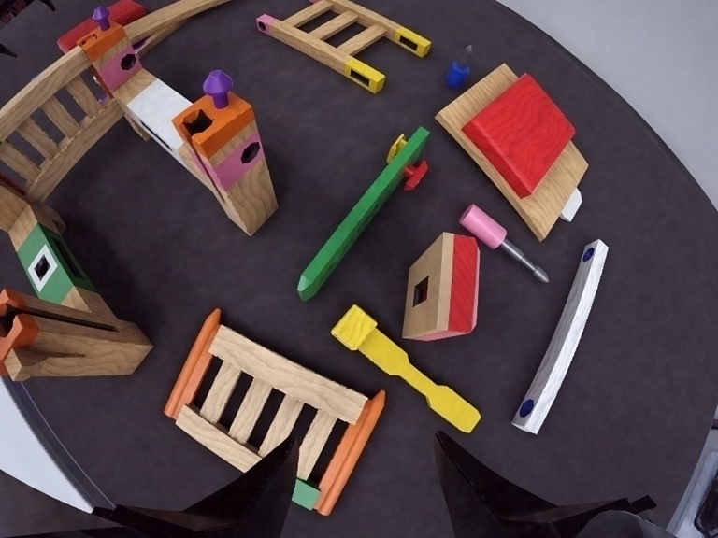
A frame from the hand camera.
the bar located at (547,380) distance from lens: 0.211 m
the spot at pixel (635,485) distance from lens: 0.211 m
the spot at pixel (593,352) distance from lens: 0.241 m
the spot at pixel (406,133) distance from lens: 0.273 m
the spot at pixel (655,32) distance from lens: 0.235 m
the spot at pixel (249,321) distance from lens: 0.222 m
